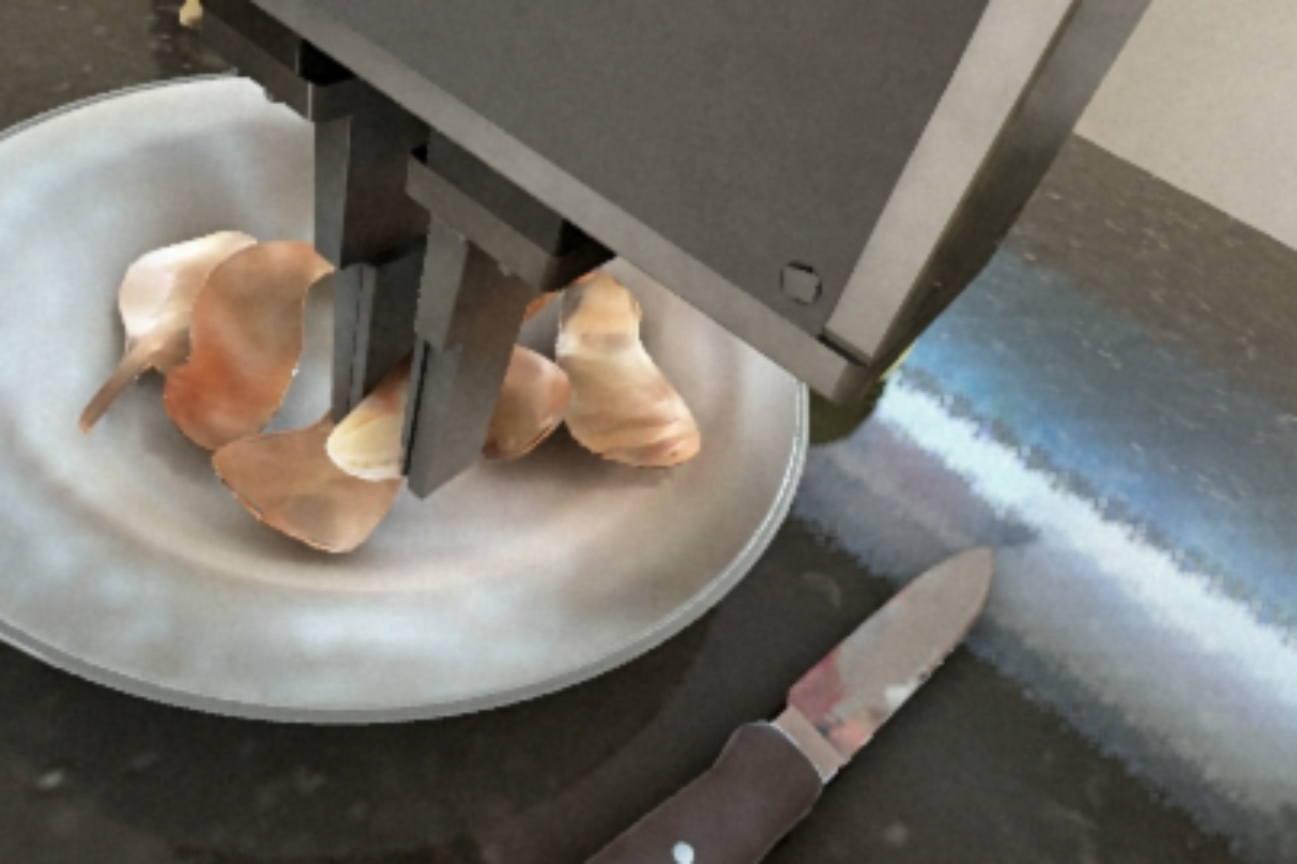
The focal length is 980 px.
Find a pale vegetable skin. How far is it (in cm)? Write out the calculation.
Position in the image: (158, 335)
Opposite edges: (119, 306), (189, 346)
Span in pixels = √((189 - 119)² + (346 - 306)²) = 81 px
Real span ≈ 2.0 cm
Depth = focal length · real span / span in pixels = 980 · 2.0 / 81 = 24.2 cm
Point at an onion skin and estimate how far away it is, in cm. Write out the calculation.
Position in the image: (232, 316)
Opposite edges: (189, 321), (298, 361)
Span in pixels = √((298 - 189)² + (361 - 321)²) = 116 px
Real span ≈ 2.7 cm
Depth = focal length · real span / span in pixels = 980 · 2.7 / 116 = 22.8 cm
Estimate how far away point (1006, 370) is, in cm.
34.6
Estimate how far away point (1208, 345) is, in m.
0.395
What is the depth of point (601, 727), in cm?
20.8
